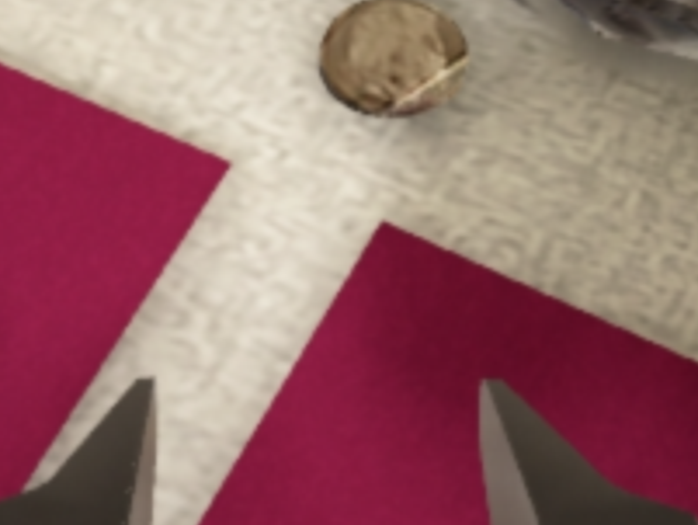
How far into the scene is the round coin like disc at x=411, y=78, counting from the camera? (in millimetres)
246
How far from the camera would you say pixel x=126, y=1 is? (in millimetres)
258
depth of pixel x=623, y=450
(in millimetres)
218
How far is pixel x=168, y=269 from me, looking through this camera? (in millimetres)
233
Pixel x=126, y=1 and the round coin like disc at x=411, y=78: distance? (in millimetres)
48
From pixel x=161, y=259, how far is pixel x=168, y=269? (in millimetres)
4
